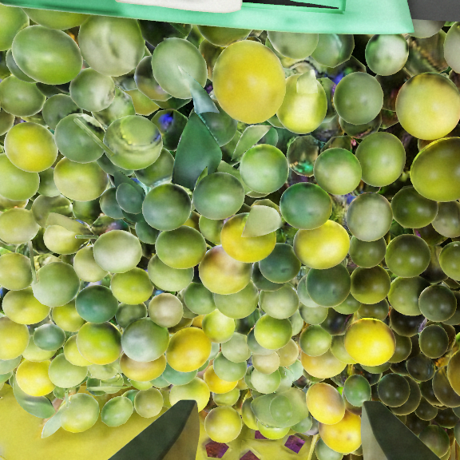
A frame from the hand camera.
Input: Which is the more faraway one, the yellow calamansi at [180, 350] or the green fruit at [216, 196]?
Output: the yellow calamansi
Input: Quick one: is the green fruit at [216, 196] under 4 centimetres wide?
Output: yes
